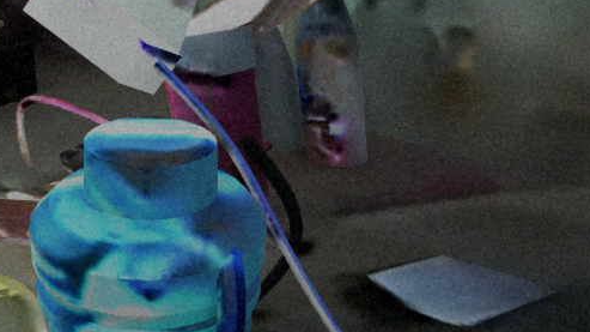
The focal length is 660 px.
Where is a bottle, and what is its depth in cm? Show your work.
Pixel: (334, 126)
Opposite edges: (298, 77), (361, 72)
Size in pixels = sqrt((361 - 298)^2 + (77 - 72)^2) = 63 px
True size ≈ 5.8 cm
Distance from the camera = focal length * true size / size in pixels = 660 * 5.8 / 63 = 60.8 cm
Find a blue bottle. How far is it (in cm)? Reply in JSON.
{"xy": [171, 305], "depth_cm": 21.5}
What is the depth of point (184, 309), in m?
0.218
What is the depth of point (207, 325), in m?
0.228
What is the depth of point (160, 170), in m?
0.214
